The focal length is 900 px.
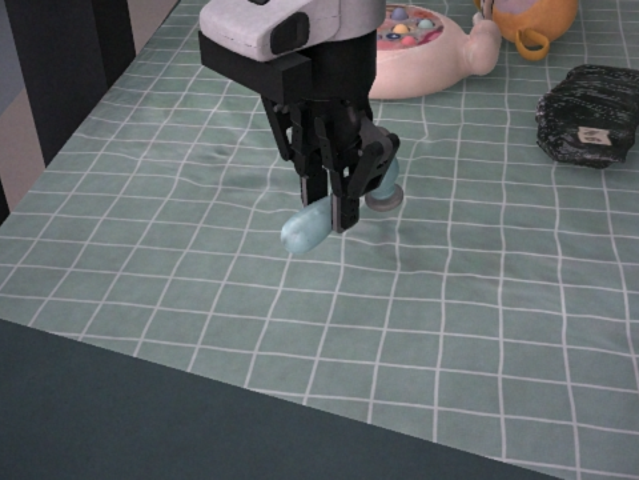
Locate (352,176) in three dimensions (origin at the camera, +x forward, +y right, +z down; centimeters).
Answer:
(69.8, 2.5, -4.9)

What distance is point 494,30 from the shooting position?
1062 mm

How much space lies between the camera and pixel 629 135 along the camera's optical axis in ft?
2.962

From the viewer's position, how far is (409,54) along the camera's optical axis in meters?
1.022

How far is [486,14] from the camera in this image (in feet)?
3.745

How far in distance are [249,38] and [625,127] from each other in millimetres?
496

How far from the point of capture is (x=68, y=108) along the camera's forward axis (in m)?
1.484

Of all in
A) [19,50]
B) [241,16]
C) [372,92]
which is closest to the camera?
[241,16]

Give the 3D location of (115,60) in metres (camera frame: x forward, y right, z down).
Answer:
(1.473, -0.332, -0.291)

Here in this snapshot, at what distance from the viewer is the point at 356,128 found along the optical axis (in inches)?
25.63

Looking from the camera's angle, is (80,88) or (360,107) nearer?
(360,107)

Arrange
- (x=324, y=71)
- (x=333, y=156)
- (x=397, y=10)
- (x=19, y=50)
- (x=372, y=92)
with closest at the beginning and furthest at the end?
(x=324, y=71), (x=333, y=156), (x=372, y=92), (x=397, y=10), (x=19, y=50)

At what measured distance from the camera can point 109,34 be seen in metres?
1.444

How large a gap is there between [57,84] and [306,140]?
88.0 centimetres

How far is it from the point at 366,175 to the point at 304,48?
10.4 centimetres

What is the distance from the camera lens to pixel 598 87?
969mm

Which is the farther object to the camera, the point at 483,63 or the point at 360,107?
the point at 483,63

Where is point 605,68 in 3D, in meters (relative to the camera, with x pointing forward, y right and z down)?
(1.005, 0.322, -0.193)

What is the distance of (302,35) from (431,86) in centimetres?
46.9

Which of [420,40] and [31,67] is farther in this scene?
[31,67]

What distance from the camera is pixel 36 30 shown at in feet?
4.623

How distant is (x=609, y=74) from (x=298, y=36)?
0.533 m

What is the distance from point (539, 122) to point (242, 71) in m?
0.446
